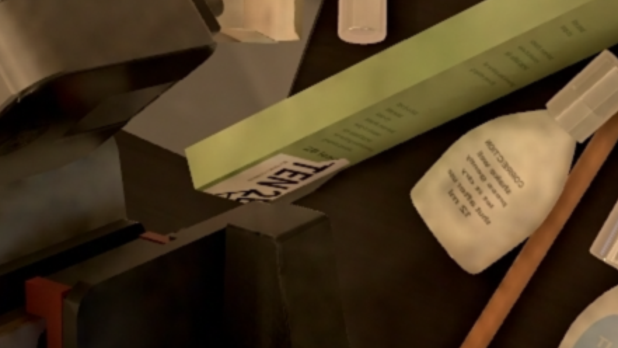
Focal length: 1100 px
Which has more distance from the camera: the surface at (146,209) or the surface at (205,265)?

The surface at (146,209)

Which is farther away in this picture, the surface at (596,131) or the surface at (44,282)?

The surface at (596,131)

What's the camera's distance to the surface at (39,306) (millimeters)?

184 mm

